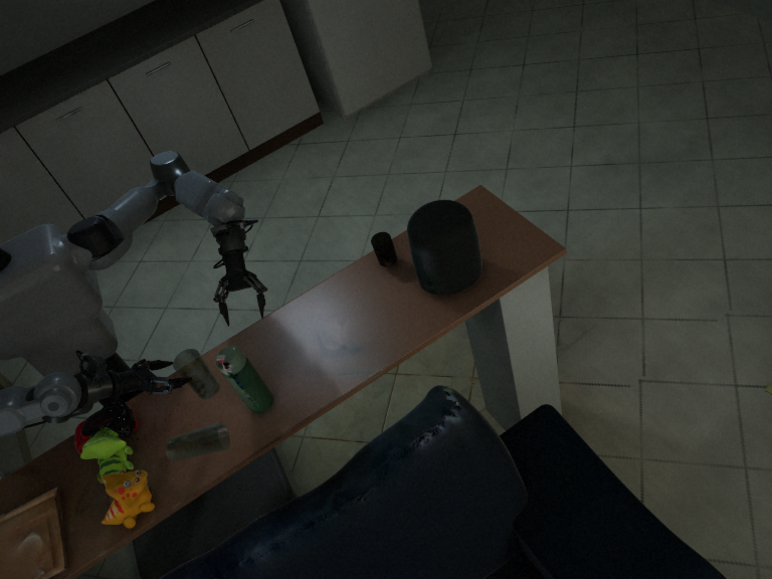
What's the overall length of the large dark cylinder at <445, 248>? Tell me briefly. The longest side of the large dark cylinder at <445, 248> is approximately 0.25 m.
Can I get the width of the large dark cylinder at <445, 248>? Tell me briefly. The breadth of the large dark cylinder at <445, 248> is about 0.18 m.
